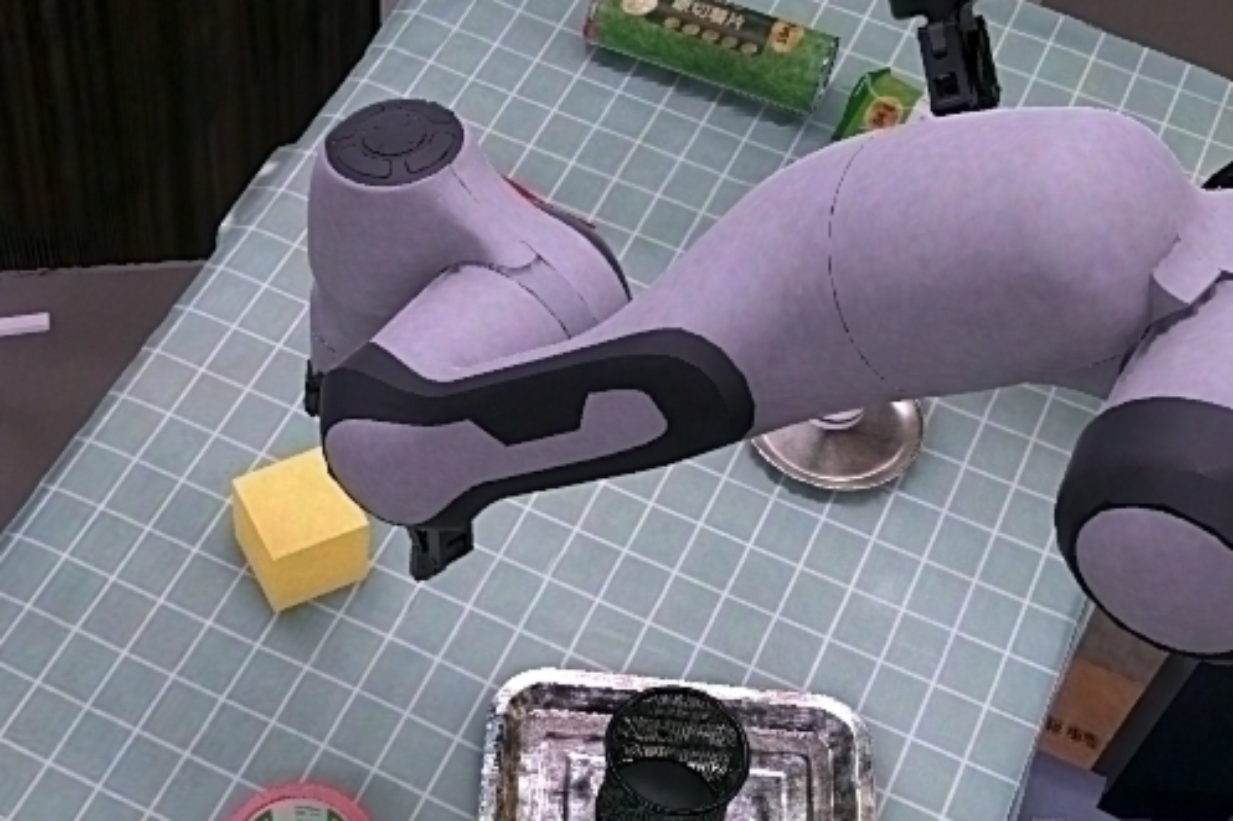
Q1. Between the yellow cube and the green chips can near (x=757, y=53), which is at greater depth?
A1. the green chips can

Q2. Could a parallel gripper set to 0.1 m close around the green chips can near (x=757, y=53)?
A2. yes

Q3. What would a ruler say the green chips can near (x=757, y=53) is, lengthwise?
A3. 0.20 m

